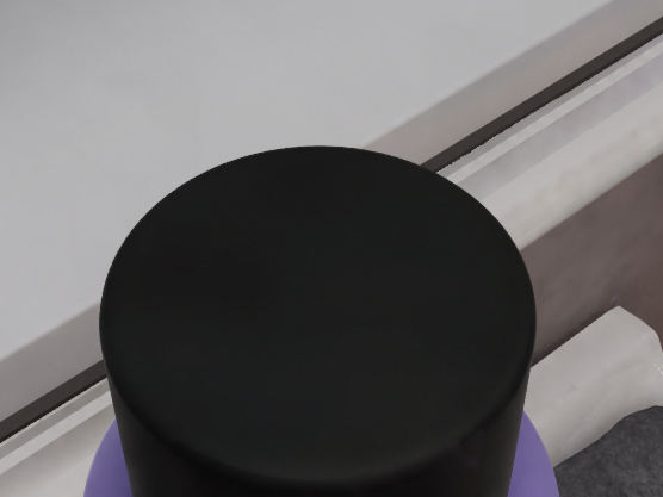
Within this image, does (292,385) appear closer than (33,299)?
Yes

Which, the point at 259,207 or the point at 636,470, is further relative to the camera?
the point at 636,470

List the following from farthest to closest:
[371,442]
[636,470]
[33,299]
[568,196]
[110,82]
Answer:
[636,470] > [568,196] > [110,82] > [33,299] > [371,442]

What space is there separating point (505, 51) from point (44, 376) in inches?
4.87

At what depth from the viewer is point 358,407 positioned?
8.6 centimetres

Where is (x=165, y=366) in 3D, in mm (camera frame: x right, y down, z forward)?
(-11, 8, 89)

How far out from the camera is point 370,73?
28.6cm

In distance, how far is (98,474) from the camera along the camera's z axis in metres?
0.11

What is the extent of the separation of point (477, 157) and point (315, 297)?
21.1 cm

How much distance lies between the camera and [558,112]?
0.31 meters

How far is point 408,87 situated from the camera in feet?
0.93

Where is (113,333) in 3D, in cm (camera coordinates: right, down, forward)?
(-1.5, 0.6, 9.0)

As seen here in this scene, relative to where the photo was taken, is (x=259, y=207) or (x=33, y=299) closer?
(x=259, y=207)

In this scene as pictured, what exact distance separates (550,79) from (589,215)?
0.38 m

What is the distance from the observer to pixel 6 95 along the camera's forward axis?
10.94 inches

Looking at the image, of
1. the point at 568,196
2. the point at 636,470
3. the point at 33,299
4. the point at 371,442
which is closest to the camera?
the point at 371,442

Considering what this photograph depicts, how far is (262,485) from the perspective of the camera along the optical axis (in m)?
0.08

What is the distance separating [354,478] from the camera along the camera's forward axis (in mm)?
83

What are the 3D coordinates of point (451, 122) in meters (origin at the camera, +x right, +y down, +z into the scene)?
(0.026, -0.028, 0.290)

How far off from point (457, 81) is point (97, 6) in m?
0.08

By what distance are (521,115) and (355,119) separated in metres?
0.05

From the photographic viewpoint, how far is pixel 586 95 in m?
0.32

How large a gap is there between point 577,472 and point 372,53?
47.7 centimetres
